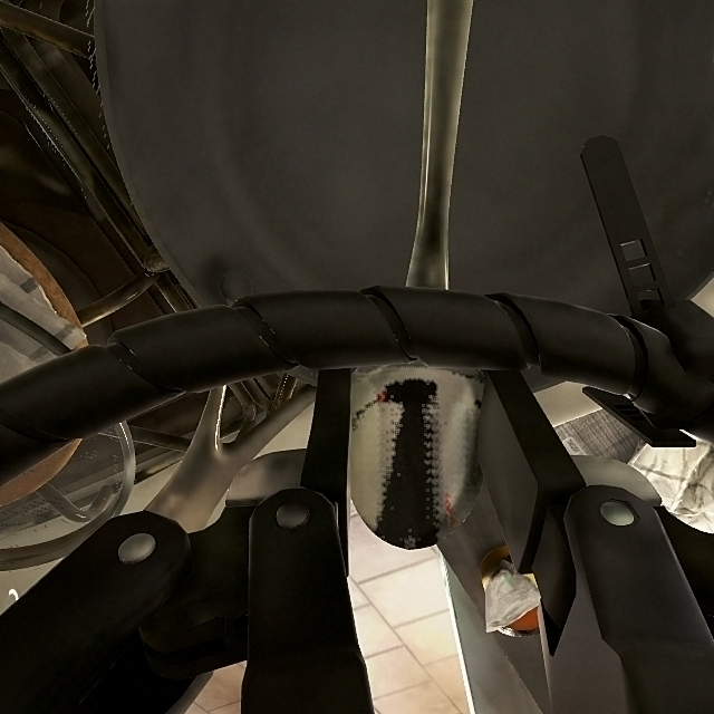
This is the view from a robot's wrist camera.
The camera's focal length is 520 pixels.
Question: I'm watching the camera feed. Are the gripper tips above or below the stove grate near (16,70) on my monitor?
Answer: In the image, the gripper tips are below the stove grate near (16,70).

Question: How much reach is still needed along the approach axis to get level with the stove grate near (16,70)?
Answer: The approach depth from the fingertips to the stove grate near (16,70) is about 13.3 cm.

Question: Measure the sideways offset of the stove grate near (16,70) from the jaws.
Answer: The lateral offset of the stove grate near (16,70) from the gripper fingertips is 14.4 cm left.

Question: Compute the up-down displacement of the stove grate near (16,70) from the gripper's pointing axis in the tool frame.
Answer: According to the wrist camera, the stove grate near (16,70) sits relative to the claw's center line at 5.9 cm up.

